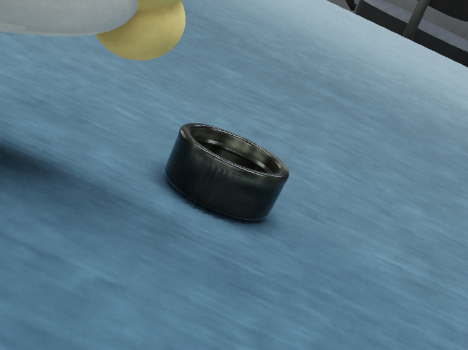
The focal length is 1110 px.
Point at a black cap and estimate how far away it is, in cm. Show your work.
Pixel: (201, 171)
Edges: (173, 146), (277, 198)
Span in pixels = sqrt((277 - 173)^2 + (198 - 146)^2) = 116 px
Real span: about 2.7 cm
Depth = focal length * real span / span in pixels = 1110 * 2.7 / 116 = 25.8 cm
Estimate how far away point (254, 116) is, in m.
0.353
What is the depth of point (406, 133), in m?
0.440
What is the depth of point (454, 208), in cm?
35.6
